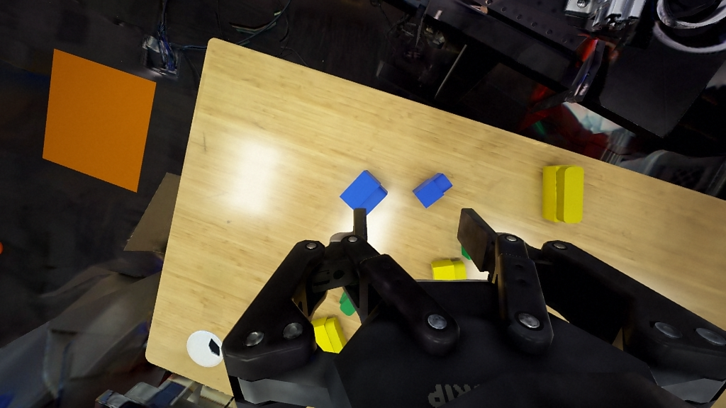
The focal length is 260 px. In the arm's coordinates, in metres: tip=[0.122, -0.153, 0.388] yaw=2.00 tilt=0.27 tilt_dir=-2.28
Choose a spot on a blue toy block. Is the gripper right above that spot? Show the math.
Blue toy block: at (365, 197)
Spot straight below the gripper: (398, 184)
Gap right in the picture ≈ -0.058 m
Gap up in the picture ≈ -0.019 m
Picture right, in the arm's axes = (cos(yaw), sin(yaw)) = (cos(2.00), sin(2.00)) = (-0.416, 0.909)
Picture up, in the arm's axes = (-sin(yaw), cos(yaw)) = (-0.909, -0.416)
Move = gap right · picture right + gap up · picture up = -0.058 · (-0.416, 0.909) + (-0.019) · (-0.909, -0.416) = (0.041, -0.045) m
New position = tip + move = (0.122, -0.153) + (0.041, -0.045) = (0.163, -0.198) m
Distance to move = √(0.041² + (-0.045)²) = 0.061 m
Lined up (within 0.02 m)? 0.061 ≥ 0.02, so no
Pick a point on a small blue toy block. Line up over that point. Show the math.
Small blue toy block: at (431, 195)
Spot straight below the gripper: (398, 184)
Gap right in the picture ≈ 0.053 m
Gap up in the picture ≈ -0.014 m
Picture right, in the arm's axes = (cos(yaw), sin(yaw)) = (cos(2.00), sin(2.00)) = (-0.416, 0.909)
Picture up, in the arm's axes = (-sin(yaw), cos(yaw)) = (-0.909, -0.416)
Move = gap right · picture right + gap up · picture up = 0.053 · (-0.416, 0.909) + (-0.014) · (-0.909, -0.416) = (-0.009, 0.054) m
New position = tip + move = (0.122, -0.153) + (-0.009, 0.054) = (0.113, -0.099) m
Distance to move = √((-0.009)² + 0.054²) = 0.055 m
Lined up already (within 0.02 m)? 0.055 ≥ 0.02, so no
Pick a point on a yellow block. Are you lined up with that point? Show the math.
Yellow block: at (568, 207)
Spot straight below the gripper: (398, 184)
Gap right in the picture ≈ 0.272 m
Gap up in the picture ≈ -0.030 m
Picture right, in the arm's axes = (cos(yaw), sin(yaw)) = (cos(2.00), sin(2.00)) = (-0.416, 0.909)
Picture up, in the arm's axes = (-sin(yaw), cos(yaw)) = (-0.909, -0.416)
Move = gap right · picture right + gap up · picture up = 0.272 · (-0.416, 0.909) + (-0.030) · (-0.909, -0.416) = (-0.086, 0.260) m
New position = tip + move = (0.122, -0.153) + (-0.086, 0.260) = (0.036, 0.107) m
Distance to move = √((-0.086)² + 0.260²) = 0.274 m
Lined up (within 0.02 m)? 0.274 ≥ 0.02, so no
